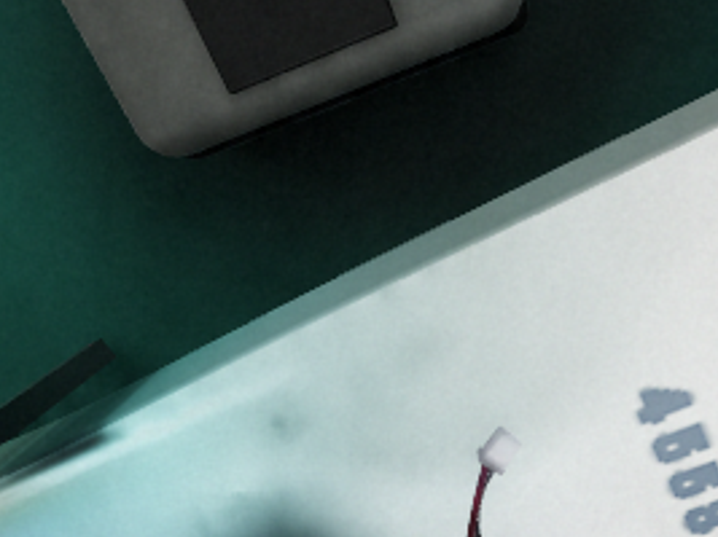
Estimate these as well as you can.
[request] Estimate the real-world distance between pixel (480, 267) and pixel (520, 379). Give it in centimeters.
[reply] 3.0 cm
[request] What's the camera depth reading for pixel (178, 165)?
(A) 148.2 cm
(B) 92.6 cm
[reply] (B) 92.6 cm
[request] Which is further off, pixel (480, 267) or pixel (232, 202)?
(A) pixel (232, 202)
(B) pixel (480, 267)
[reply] (A) pixel (232, 202)
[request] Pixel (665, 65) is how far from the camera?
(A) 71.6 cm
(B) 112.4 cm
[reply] (A) 71.6 cm
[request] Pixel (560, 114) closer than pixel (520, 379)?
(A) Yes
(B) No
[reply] (B) No
